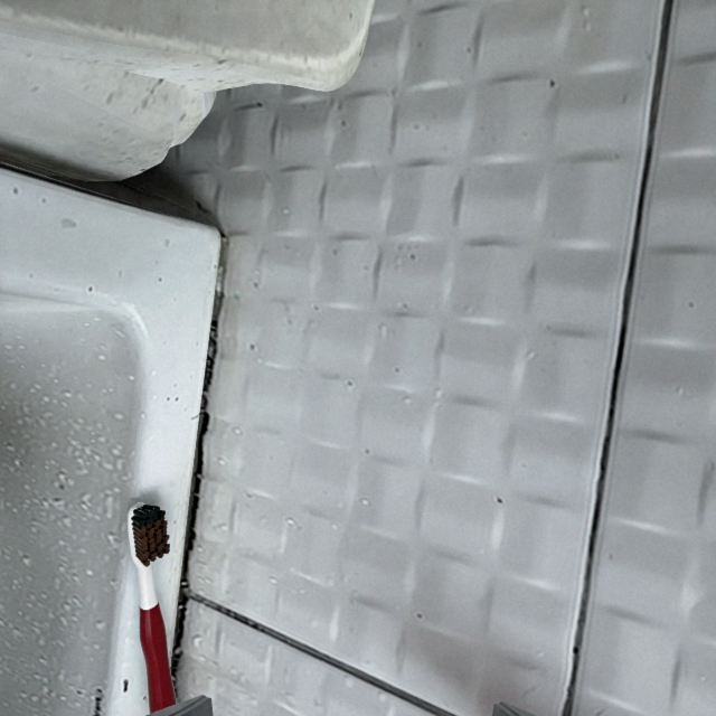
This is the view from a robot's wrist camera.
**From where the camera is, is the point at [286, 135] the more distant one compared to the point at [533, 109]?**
Yes

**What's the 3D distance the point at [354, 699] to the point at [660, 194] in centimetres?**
26.9

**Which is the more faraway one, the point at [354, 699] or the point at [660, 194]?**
point at [354, 699]

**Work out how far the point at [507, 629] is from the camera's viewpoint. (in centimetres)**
27.3

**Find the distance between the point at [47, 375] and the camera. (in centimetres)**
37.3

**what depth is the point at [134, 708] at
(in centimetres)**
35.7

